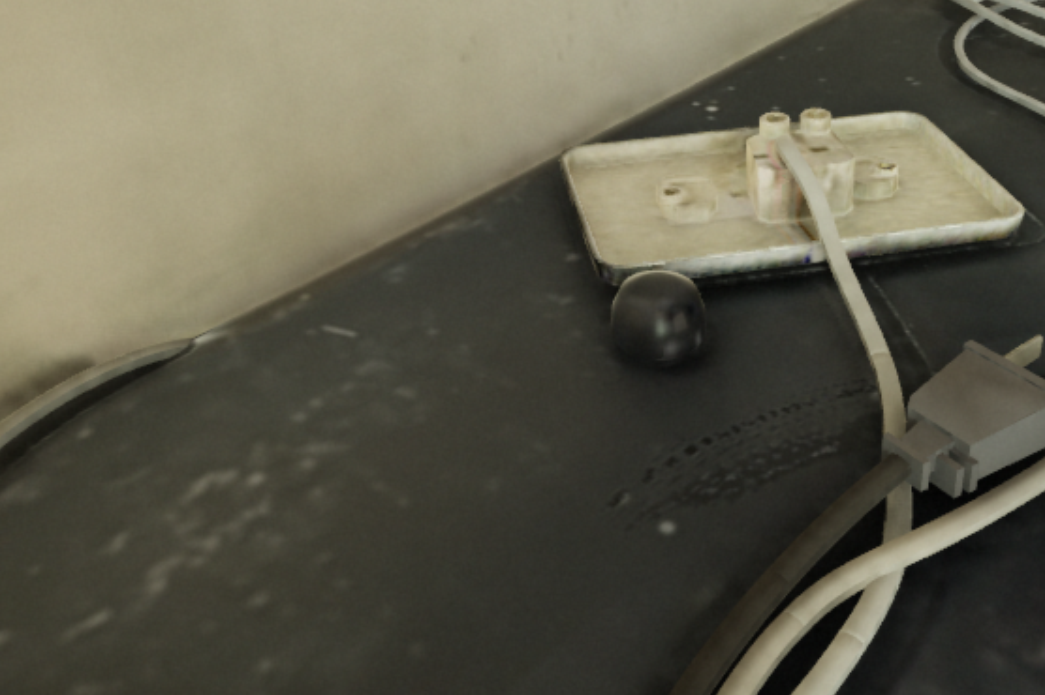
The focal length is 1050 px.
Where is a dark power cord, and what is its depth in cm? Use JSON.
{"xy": [998, 406], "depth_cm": 20.8}
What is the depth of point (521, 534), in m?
0.211
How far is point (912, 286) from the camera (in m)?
0.278
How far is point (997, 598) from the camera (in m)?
0.191
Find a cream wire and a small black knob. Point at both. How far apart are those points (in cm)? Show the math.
Cream wire: pixel (882, 562), depth ~ 19.1 cm
Small black knob: pixel (647, 299), depth ~ 25.3 cm
Gap across the image ~ 5.8 cm
Depth gap = 25.3 - 19.1 = 6.2 cm
Straight-line distance = sqrt(gap across the image**2 + depth gap**2) = sqrt(5.8**2 + 6.2**2) = 8.5 cm
